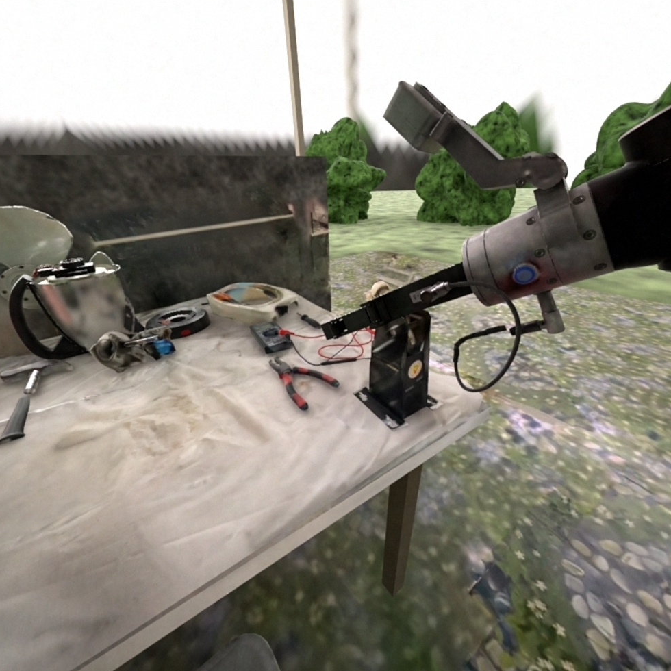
- less depth (the cream ring-shaped housing located at (229,307) vs the motor located at (118,349)): The motor.
- distance from the surface at (509,173) to the surface at (103,304): 30.5 in.
- real distance the surface at (594,648) to the cream ring-shaped housing located at (229,307): 49.5 in.
- nearer to lens (the surface at (509,173) / the red handled pliers located at (281,365)): The surface at (509,173).
- est. distance the surface at (259,670) to the red handled pliers located at (281,365): 21.5 in.
